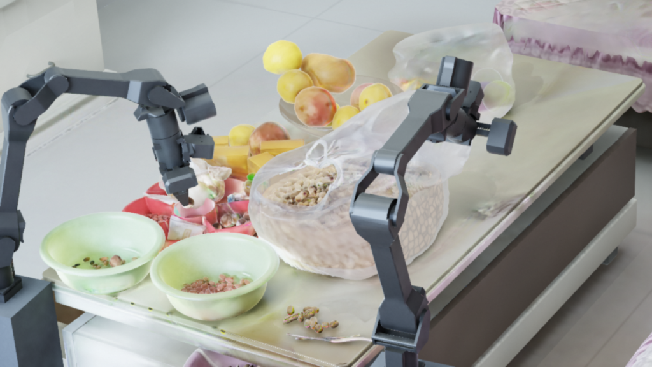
Check whether the round reddish fruit at 312,99 measures more than 0.2 m from side to side.
=> Nope
Please report the distance between the lens and the round reddish fruit at 312,99. [metres]
=> Along the camera's viewing axis, the round reddish fruit at 312,99 is 3.82 m out.
Give the depth of the green bowl at 126,244 relative to the camera. [metres]
=> The green bowl at 126,244 lies at roughly 3.58 m from the camera.
